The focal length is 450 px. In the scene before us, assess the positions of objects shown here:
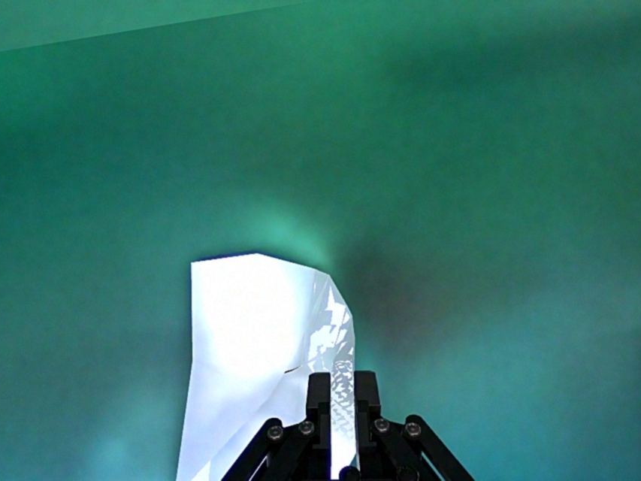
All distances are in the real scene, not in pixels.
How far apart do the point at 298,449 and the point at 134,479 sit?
0.454 feet

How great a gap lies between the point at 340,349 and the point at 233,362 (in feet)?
0.20

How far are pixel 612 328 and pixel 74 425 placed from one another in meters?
0.28

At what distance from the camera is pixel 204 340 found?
225 mm

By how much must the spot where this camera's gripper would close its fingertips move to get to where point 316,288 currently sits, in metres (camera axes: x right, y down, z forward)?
(-0.010, -0.032, 0.045)

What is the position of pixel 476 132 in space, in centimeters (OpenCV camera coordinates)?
(8.2, -5.7, 23.4)

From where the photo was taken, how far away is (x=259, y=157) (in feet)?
0.76

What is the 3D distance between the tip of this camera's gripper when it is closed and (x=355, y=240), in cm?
7.9

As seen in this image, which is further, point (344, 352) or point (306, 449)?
point (344, 352)

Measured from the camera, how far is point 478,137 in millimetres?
234

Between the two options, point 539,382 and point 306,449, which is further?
point 539,382

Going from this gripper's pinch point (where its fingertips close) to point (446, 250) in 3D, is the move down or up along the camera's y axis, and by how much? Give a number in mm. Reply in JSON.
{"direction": "up", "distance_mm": 50}

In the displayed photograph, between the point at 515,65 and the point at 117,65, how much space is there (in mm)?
205

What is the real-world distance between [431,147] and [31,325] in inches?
8.73

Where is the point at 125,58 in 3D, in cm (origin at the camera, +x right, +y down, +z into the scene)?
(-9.9, -9.2, 23.2)

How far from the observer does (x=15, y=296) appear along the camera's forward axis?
23.1 cm

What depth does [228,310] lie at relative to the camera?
22.5 cm

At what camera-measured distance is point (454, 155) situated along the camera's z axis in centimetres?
23.4

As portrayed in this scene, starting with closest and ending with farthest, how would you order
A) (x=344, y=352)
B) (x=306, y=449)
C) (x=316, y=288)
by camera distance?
(x=306, y=449) → (x=344, y=352) → (x=316, y=288)

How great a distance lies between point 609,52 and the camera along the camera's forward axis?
235 millimetres

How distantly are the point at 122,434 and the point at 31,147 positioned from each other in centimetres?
15.1

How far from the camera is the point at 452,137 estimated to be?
0.767 ft

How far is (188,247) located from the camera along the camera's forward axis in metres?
0.23

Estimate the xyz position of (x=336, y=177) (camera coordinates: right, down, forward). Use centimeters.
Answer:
(0.8, -3.2, 23.3)

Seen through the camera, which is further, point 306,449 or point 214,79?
point 214,79

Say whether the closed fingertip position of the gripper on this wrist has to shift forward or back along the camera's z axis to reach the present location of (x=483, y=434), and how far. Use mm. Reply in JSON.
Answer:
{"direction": "forward", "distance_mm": 55}

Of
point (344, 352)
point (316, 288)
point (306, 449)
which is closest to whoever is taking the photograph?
point (306, 449)
